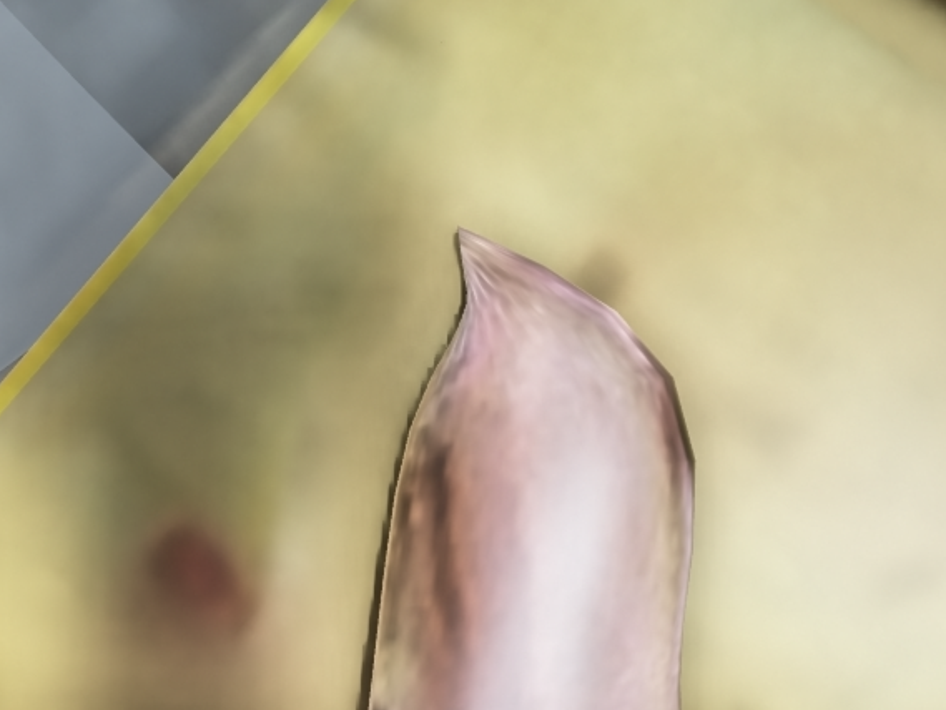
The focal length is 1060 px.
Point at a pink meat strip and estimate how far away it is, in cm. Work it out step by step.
Location: (561, 634)
Endpoints: (379, 620), (681, 647)
Apparent size = sqrt((681 - 379)^2 + (647 - 620)^2) = 303 px
Actual size ≈ 3.2 cm
Depth = focal length * actual size / apparent size = 1060 * 3.2 / 303 = 11.2 cm
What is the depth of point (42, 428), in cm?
12.0
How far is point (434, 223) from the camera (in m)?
0.116
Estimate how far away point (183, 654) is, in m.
0.120
